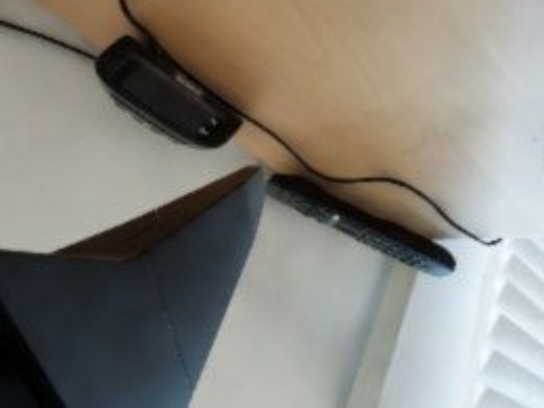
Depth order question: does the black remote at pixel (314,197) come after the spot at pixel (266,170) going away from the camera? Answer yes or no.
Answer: No.
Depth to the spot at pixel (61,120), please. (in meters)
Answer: Roughly 0.358 m from the viewpoint.
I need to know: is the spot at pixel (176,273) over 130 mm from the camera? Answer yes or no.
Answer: No.
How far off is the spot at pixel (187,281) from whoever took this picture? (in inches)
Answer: Roughly 3.2 in from the viewpoint.
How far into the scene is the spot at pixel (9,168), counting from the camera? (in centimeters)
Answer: It's roughly 34.3 cm from the lens.
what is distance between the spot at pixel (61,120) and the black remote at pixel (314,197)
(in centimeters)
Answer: Roughly 21.6 cm in a straight line.
